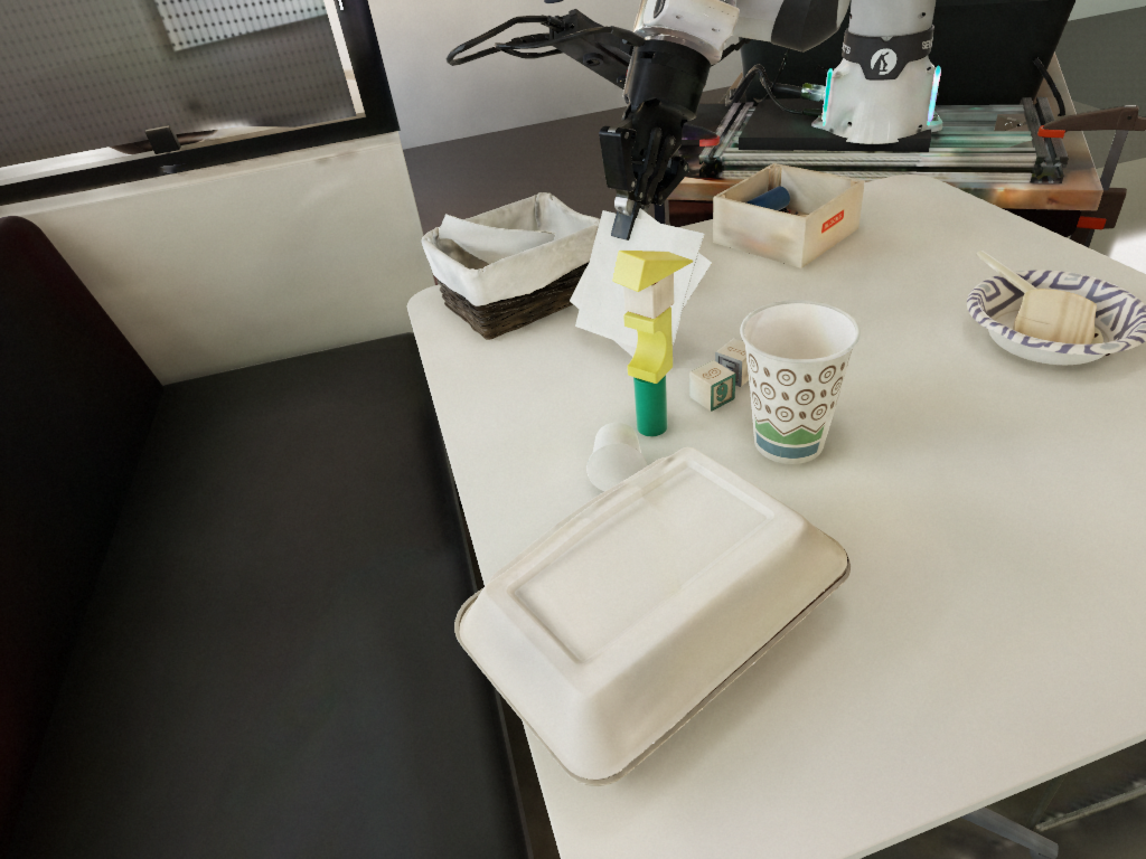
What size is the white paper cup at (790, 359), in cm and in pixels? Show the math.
Real size ≈ 13.1 cm
Edge pixels: (760, 452), (810, 301)
Size in the image = √((810 - 760)² + (452 - 301)²) = 159 px
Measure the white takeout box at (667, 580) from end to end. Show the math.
Real size ≈ 20.8 cm
Edge pixels: (516, 712), (768, 494)
Size in the image = √((768 - 516)² + (712 - 494)²) = 333 px
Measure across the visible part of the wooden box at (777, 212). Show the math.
Real size ≈ 18.8 cm
Edge pixels: (714, 201), (858, 228)
Size in the image = √((858 - 714)² + (228 - 201)²) = 147 px
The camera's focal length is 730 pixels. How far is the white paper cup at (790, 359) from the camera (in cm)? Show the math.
Distance = focal length × real size / size in the image = 730 × 13.1 / 159 = 60.1 cm
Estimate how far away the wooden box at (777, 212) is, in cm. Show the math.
Distance = focal length × real size / size in the image = 730 × 18.8 / 147 = 93.4 cm
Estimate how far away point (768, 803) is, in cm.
40.3
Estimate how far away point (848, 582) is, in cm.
51.2
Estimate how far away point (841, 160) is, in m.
1.091
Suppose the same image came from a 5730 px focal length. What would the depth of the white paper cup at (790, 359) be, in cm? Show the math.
Distance = focal length × real size / size in the image = 5730 × 13.1 / 159 = 472.1 cm
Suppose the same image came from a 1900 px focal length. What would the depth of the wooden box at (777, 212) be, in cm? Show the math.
Distance = focal length × real size / size in the image = 1900 × 18.8 / 147 = 243.0 cm
